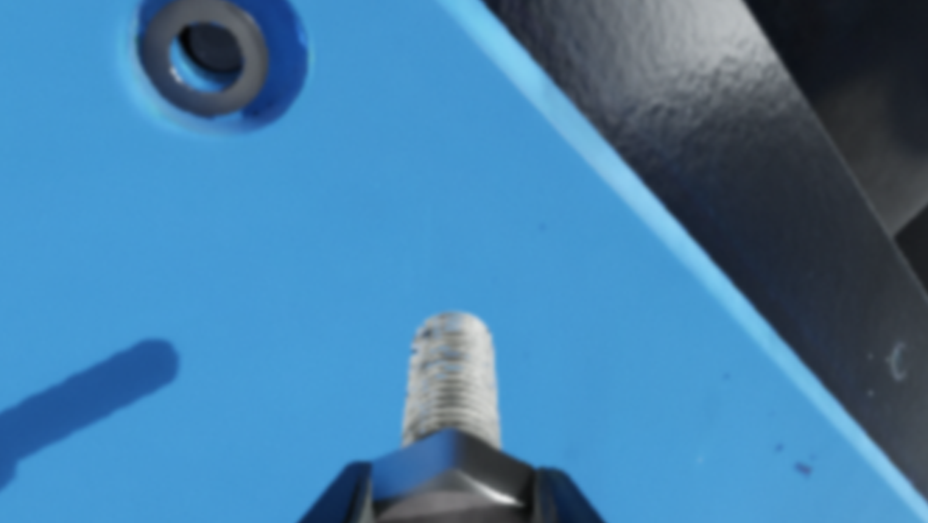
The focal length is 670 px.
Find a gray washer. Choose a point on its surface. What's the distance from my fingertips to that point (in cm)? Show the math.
Where the fingertips would meet: pixel (448, 506), depth ≈ 9.3 cm
Gray washer: pixel (160, 29), depth ≈ 16.2 cm
Forward = object depth - fingertip depth = 16.2 - 9.3 = 6.9 cm
Right of the fingertips ≈ -6.9 cm
Down from the fingertips ≈ -8.7 cm
Straight-line distance = √(forward² + right² + down²) = √(6.9² + (-6.9)² + (-8.7)²) = 13.1 cm
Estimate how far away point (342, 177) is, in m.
0.180
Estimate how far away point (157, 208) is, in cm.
16.8
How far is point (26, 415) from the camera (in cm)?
17.9
